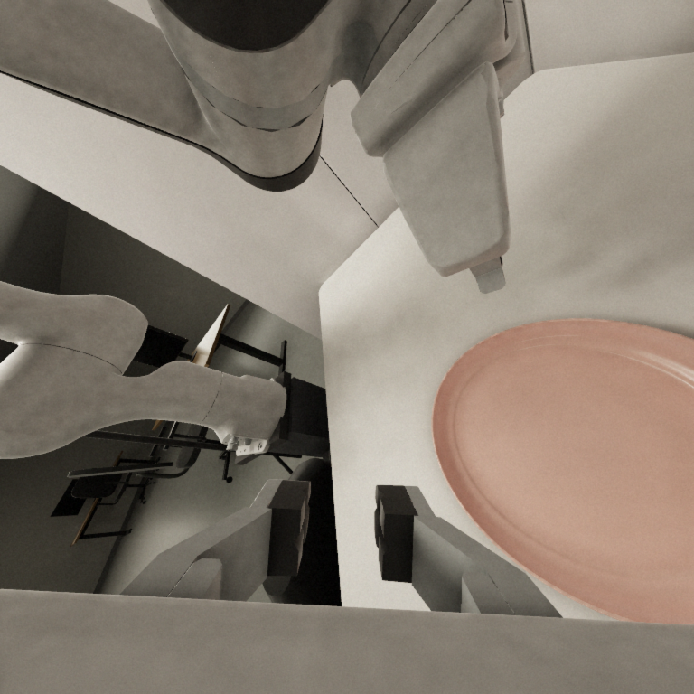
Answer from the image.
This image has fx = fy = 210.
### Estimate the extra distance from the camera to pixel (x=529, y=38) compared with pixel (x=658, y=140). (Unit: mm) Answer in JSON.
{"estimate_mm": 181}

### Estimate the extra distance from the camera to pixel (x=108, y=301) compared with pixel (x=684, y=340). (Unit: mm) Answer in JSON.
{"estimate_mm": 210}

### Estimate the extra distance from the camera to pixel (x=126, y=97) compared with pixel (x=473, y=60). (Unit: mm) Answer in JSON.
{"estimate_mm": 73}

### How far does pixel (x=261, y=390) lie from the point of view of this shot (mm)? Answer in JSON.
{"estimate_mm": 474}

